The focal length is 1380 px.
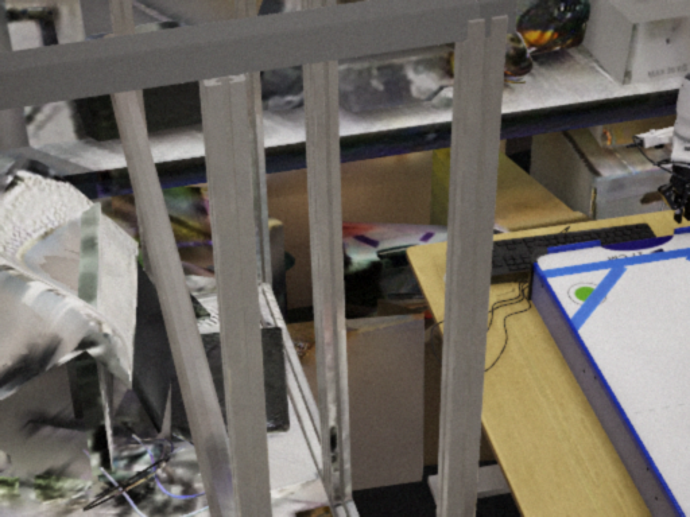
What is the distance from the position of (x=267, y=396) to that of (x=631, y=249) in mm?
837

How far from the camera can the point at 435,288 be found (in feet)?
9.710

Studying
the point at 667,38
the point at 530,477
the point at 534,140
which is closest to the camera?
the point at 530,477

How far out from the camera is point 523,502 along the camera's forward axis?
96.95 inches

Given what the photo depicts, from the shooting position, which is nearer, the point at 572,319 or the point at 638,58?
the point at 572,319

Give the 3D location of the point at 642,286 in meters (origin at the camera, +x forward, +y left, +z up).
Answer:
(2.818, -0.605, -0.056)

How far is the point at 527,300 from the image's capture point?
291.9 cm

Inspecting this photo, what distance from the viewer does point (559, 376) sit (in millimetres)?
2732

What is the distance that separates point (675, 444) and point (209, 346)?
947 mm

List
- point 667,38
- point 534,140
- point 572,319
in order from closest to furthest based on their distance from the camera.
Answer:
point 572,319 < point 667,38 < point 534,140

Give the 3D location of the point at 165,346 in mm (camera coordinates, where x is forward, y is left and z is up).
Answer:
(2746, 357, -175)

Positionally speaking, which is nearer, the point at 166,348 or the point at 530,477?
the point at 530,477

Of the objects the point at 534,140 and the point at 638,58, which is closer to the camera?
the point at 638,58

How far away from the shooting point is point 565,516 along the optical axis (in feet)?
7.992

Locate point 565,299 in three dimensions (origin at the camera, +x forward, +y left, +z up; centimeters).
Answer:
(278.5, -44.3, -8.3)

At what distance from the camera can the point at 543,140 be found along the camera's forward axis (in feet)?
12.215

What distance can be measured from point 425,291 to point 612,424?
0.561 m

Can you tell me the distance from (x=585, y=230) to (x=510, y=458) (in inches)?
28.17

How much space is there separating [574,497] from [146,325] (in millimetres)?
873

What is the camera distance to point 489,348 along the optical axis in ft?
9.194

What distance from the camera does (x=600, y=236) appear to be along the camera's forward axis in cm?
305.6

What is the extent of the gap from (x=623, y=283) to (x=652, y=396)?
1.117 feet

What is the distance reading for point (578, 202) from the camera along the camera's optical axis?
139.36 inches
